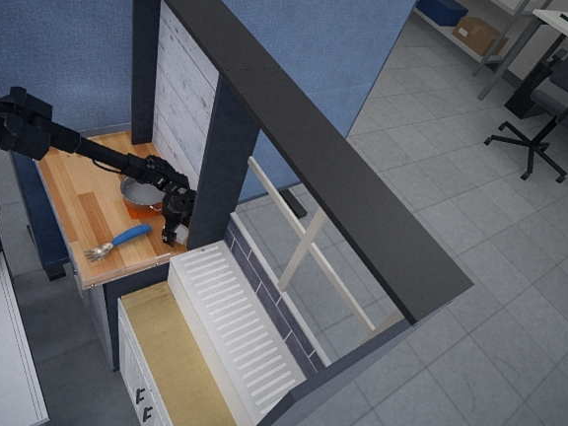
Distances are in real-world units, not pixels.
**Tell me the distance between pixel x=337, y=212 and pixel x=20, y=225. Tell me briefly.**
About 137.1 centimeters apart.

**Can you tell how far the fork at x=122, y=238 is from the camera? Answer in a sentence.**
The camera is 83.0 centimeters from the fork at x=122, y=238.

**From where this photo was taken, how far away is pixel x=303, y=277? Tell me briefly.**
Somewhere near 159.8 centimeters.

